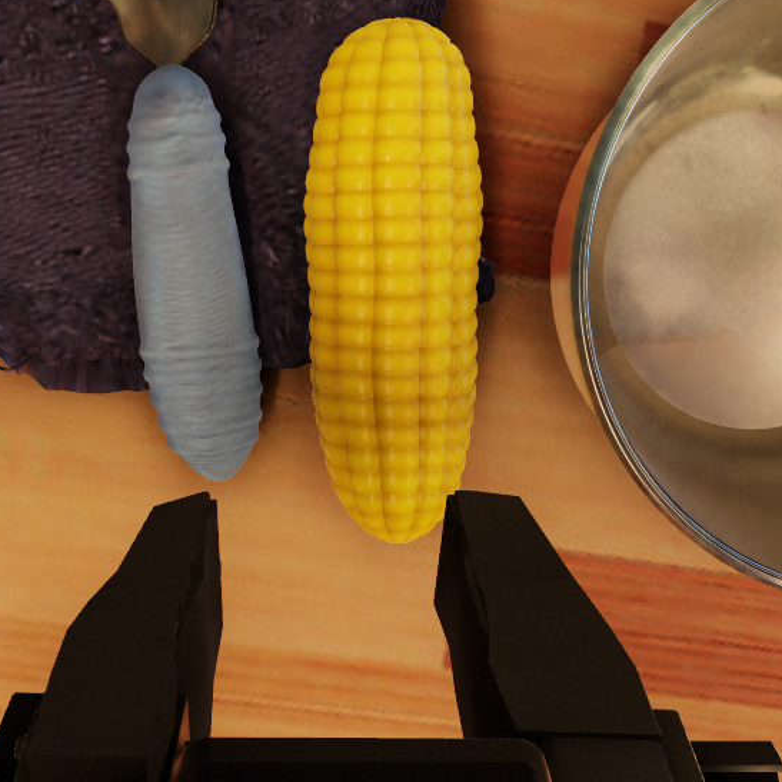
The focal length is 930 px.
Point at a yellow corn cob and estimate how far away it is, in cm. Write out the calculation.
Pixel: (401, 249)
Edge pixels: (393, 18), (393, 543)
Apparent size = 543 - 18 = 525 px
True size ≈ 9.4 cm
Distance from the camera = focal length * true size / apparent size = 930 * 9.4 / 525 = 16.7 cm
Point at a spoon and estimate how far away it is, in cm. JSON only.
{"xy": [200, 252], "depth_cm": 17.4}
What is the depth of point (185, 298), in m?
0.176
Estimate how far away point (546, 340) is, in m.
0.203
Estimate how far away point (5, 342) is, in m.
0.185
